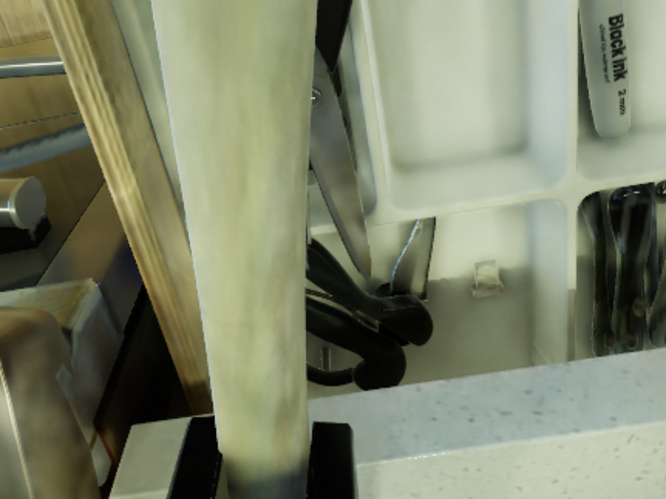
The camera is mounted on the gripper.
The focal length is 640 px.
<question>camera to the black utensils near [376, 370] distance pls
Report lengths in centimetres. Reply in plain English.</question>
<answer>The picture puts the black utensils near [376, 370] at a depth of 36.9 centimeters.</answer>
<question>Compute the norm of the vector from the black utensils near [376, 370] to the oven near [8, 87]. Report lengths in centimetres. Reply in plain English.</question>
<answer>The Euclidean distance from the black utensils near [376, 370] to the oven near [8, 87] measures 60.7 centimeters.</answer>
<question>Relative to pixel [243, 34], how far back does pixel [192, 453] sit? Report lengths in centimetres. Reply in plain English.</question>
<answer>The front-to-back separation from pixel [243, 34] back to pixel [192, 453] is 3.9 centimeters.</answer>
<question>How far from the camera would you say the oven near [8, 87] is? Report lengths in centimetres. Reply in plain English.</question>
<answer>By my estimate, the oven near [8, 87] is 73.3 centimeters from the camera.</answer>
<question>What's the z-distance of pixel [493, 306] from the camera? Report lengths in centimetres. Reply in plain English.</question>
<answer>Relative to the camera, pixel [493, 306] sits at a depth of 40.1 centimeters.</answer>
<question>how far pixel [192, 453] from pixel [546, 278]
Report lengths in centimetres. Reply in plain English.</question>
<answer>Straight-line distance, pixel [192, 453] to pixel [546, 278]: 30.3 centimeters.</answer>
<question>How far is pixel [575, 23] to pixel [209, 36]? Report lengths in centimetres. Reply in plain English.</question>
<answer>distance from pixel [575, 23] to pixel [209, 36] is roughly 25.0 centimeters</answer>
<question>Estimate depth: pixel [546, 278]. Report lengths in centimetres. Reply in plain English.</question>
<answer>The z-distance from the camera to pixel [546, 278] is 36.7 centimeters.</answer>
